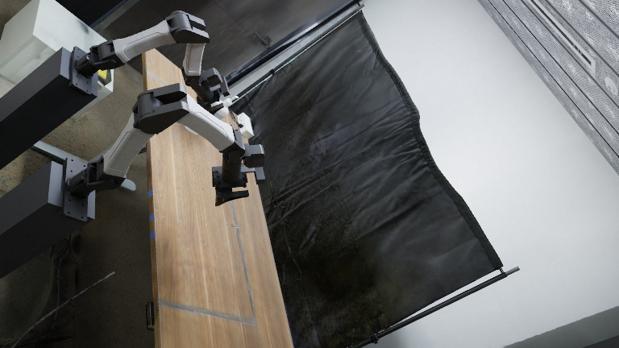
**distance from camera to pixel (604, 305)? No need to be exact. Tell me briefly.**
The distance from the camera to pixel (604, 305) is 2.0 m.

**Work out how far the white power outlet box @ (244, 127) is from the camera's viewpoint. No need to be exact. Use a full sentence.**
The depth at the white power outlet box @ (244, 127) is 2.4 m.

**Estimate depth: pixel (264, 323). No need to be exact. Tell me briefly.**
The distance from the camera to pixel (264, 323) is 1.7 m.

**Depth of pixel (553, 119) minus depth of pixel (536, 23)? No need to be exact. Use a full sentence.**
Measured from the camera, pixel (553, 119) sits behind pixel (536, 23) by 0.3 m.

**Using depth, how far is the white power outlet box @ (244, 127) from pixel (536, 23)? No need to be exact. Use a full sentence.**
The white power outlet box @ (244, 127) and pixel (536, 23) are 1.5 m apart.

**Now determine: pixel (304, 79) or pixel (28, 288), which is farther from the camera? Use a full sentence.**
Seen from the camera, of pixel (304, 79) and pixel (28, 288) the further one is pixel (304, 79).

**How far from pixel (28, 288) is pixel (264, 323)? No need to be exact. Tell me briefly.**
The distance of pixel (264, 323) from pixel (28, 288) is about 1.1 m.

**What distance separates pixel (577, 295) from the camera? No need to be exact. Tell me briefly.**
Measured from the camera, pixel (577, 295) is 2.0 m away.

